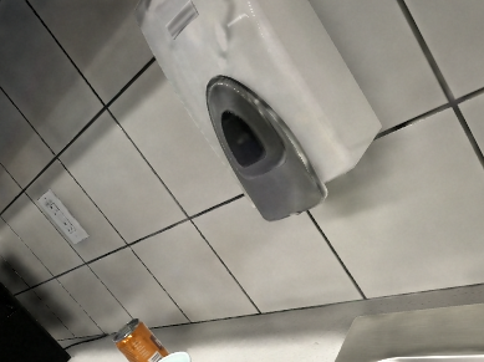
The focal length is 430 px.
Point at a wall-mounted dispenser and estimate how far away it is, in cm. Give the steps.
Position in the image: (240, 126)
Opposite edges: (217, 74), (301, 213)
Size in pixels = √((301 - 217)² + (213 - 74)²) = 162 px
True size ≈ 14.1 cm
Depth = focal length · true size / size in pixels = 430 · 14.1 / 162 = 37.4 cm
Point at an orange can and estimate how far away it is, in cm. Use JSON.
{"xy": [142, 356], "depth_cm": 70.6}
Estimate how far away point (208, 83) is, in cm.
37.2
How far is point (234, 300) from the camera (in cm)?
72.8
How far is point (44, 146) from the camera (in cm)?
75.6
